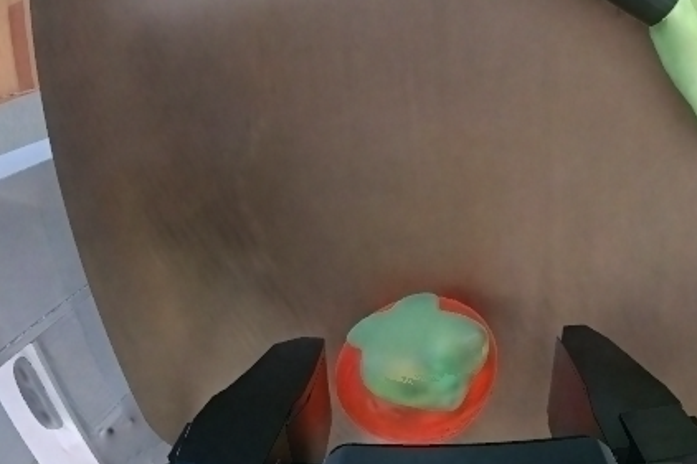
**Question:** L/R offset to pixel (309, 321) from the tips, in cm?
**Answer:** left 3.7

**Question:** What is the forward (approach-axis) distance from the jaw tips to pixel (309, 321), in cm? Leave out the unit.
**Answer:** 2.7

**Question:** I need to line up with pixel (545, 435). How far sideways, in cm?
**Answer:** right 3.6

**Question:** Along the tool's up/down axis, how far is pixel (545, 435) from the gripper's pointing line, in cm?
**Answer:** down 4.4

